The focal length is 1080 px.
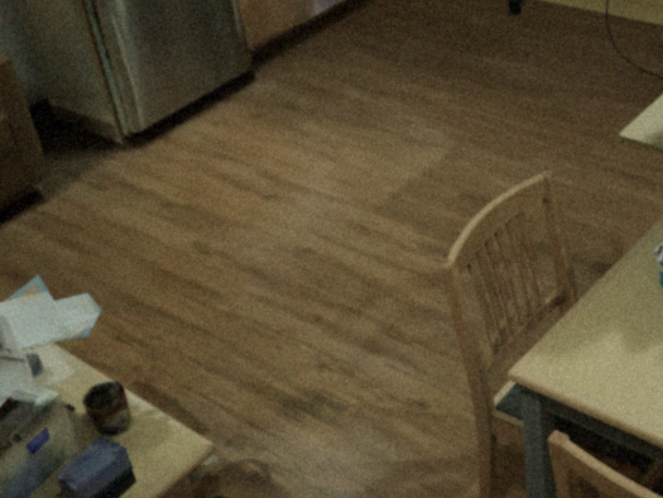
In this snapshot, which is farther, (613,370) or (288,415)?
(288,415)

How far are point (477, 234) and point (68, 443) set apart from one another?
1.149 metres

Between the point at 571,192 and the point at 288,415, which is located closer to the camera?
the point at 288,415

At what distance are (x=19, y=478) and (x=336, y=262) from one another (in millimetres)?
1679

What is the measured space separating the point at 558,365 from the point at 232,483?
1282 millimetres

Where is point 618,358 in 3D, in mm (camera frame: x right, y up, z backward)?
(606, -231, -2273)

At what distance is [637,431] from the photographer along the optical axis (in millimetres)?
2113

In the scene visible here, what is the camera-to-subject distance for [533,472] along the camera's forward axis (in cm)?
246.1

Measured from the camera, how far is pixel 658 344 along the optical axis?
2289 millimetres

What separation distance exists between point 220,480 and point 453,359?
84.4cm

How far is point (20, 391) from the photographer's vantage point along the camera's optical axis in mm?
2650

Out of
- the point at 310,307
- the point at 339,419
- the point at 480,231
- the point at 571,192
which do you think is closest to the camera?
the point at 480,231

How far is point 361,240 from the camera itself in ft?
13.514

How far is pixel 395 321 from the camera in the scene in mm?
3698

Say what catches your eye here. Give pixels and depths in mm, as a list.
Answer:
- wooden chair [489, 221]: 2612 mm

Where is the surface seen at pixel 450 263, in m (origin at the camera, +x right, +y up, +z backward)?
(0.271, -0.033, -2.470)

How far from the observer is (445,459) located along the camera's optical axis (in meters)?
3.153

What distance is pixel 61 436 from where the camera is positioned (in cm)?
271.4
